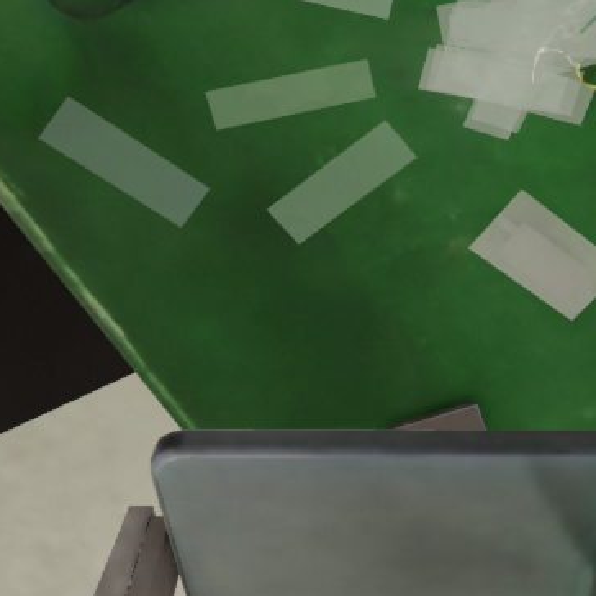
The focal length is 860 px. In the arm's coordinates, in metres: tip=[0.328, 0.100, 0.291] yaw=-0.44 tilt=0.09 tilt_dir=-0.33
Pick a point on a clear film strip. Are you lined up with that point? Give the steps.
Clear film strip: pixel (164, 195)
Where the gripper would land: (333, 75)
Error right in the image ≈ -0.068 m
Error up in the image ≈ -0.048 m
Image right, in the arm's axes = (cos(yaw), sin(yaw)) = (cos(-0.44), sin(-0.44)) = (0.905, -0.426)
Image up, in the arm's axes = (-sin(yaw), cos(yaw)) = (0.426, 0.905)
Move = error right · image right + error up · image up = -0.068 · (0.905, -0.426) + (-0.048) · (0.426, 0.905) = (-0.082, -0.014) m
Target = tip + move = (0.328, 0.100) + (-0.082, -0.014) = (0.246, 0.086) m
Length of the move = √((-0.082)² + (-0.014)²) = 0.083 m
Lined up (within 0.02 m)? 0.083 ≥ 0.02, so no
